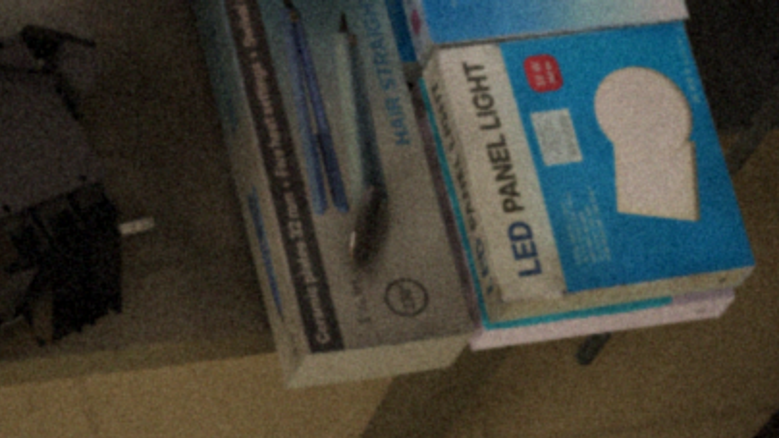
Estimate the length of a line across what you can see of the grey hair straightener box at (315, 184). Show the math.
Physical span ~ 11.7 cm
Edges: (241, 203), (425, 157)
Apparent span = sqrt((425 - 241)**2 + (203 - 157)**2) = 190 px
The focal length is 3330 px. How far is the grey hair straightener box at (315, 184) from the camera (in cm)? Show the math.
Depth = focal length * physical span / apparent span = 3330 * 11.7 / 190 = 205.1 cm
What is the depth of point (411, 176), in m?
2.044
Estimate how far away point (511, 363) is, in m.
2.852
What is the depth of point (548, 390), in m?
2.850
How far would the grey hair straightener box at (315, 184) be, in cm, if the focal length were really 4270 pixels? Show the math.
Depth = focal length * physical span / apparent span = 4270 * 11.7 / 190 = 262.9 cm
